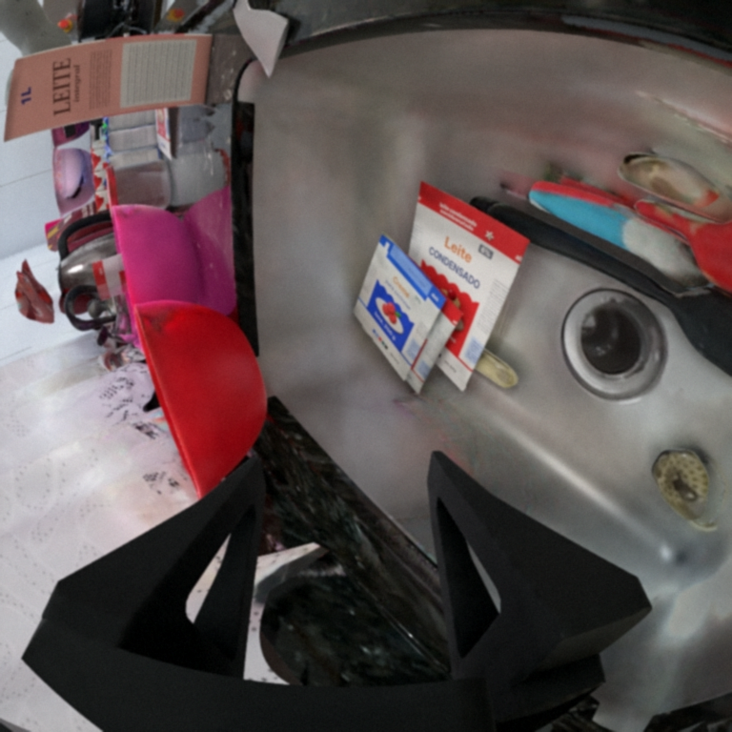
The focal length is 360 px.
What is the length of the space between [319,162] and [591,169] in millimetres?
238

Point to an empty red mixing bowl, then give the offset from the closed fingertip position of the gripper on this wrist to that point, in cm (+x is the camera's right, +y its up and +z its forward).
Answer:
[186,366], offset (-13.6, 3.3, 15.2)

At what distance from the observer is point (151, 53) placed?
0.638 feet

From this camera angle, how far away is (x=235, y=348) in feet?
1.02

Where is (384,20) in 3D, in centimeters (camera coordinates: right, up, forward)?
(0.8, 14.8, 10.7)

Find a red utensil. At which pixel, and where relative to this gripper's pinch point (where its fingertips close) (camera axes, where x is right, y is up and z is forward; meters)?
(708, 255), offset (0.216, 0.101, 0.032)

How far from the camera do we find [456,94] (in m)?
0.24

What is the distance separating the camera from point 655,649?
16.1cm

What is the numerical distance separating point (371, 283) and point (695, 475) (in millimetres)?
356

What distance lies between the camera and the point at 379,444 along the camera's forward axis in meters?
0.35

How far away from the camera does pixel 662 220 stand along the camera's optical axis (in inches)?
6.55

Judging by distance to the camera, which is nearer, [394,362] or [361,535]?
[361,535]

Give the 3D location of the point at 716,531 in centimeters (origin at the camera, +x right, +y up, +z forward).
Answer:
(30.6, -14.4, 18.9)

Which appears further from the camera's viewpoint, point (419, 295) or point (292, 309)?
point (292, 309)

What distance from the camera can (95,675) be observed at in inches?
1.09

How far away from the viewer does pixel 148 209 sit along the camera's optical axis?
0.36 metres

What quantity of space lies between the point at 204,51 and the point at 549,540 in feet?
1.33

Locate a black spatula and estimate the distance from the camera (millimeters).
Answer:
[700,309], 165 millimeters

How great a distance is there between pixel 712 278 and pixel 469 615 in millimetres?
237

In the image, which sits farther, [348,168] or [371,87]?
[348,168]
